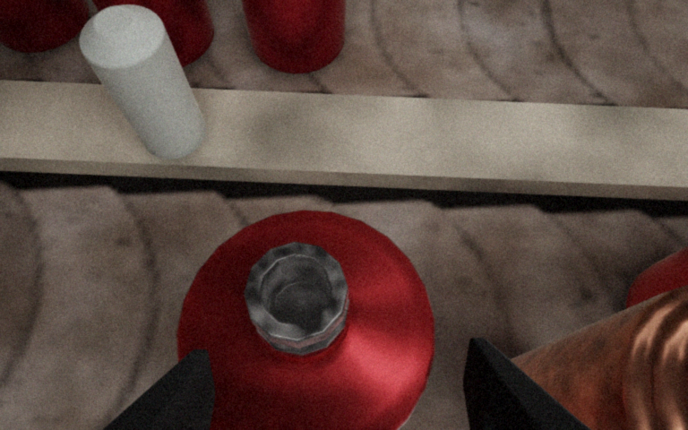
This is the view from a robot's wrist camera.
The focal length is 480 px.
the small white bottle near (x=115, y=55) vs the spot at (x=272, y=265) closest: The spot at (x=272, y=265).
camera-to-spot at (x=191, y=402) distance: 9 centimeters.
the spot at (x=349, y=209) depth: 34 centimeters.
